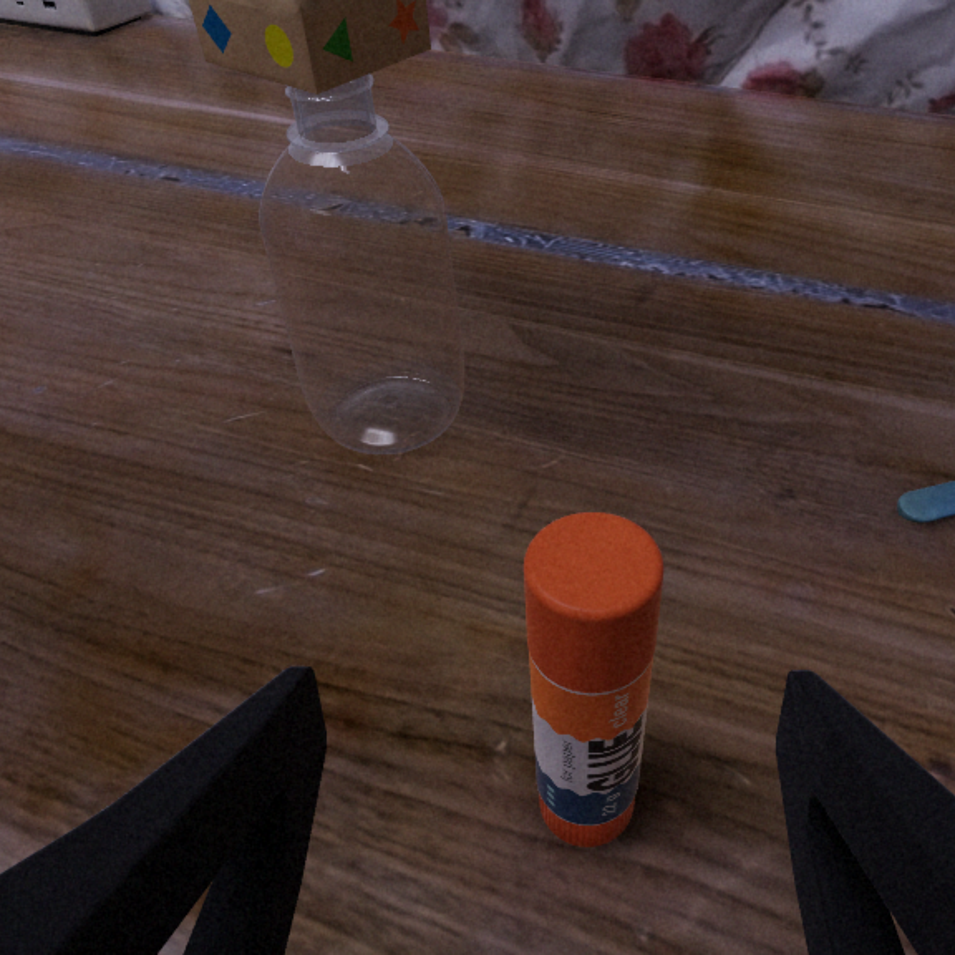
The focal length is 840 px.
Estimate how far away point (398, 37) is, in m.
0.24
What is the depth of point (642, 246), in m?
0.46
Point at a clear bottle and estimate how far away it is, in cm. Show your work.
Location: (377, 339)
Edges: (273, 279), (450, 253)
Apparent size = √((450 - 273)² + (279 - 253)²) = 179 px
True size ≈ 6.0 cm
Depth = focal length · true size / apparent size = 840 · 6.0 / 179 = 28.2 cm
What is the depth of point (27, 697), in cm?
25.3
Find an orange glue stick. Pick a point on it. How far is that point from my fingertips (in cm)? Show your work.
Where the fingertips would meet: at (551, 704), depth ≈ 10.8 cm
Orange glue stick: at (586, 788), depth ≈ 19.7 cm
Forward = object depth - fingertip depth = 19.7 - 10.8 = 8.9 cm
Right of the fingertips ≈ 0.6 cm
Down from the fingertips ≈ 4.4 cm
Total distance = √(forward² + right² + down²) = √(8.9² + 0.6² + 4.4²) = 9.9 cm
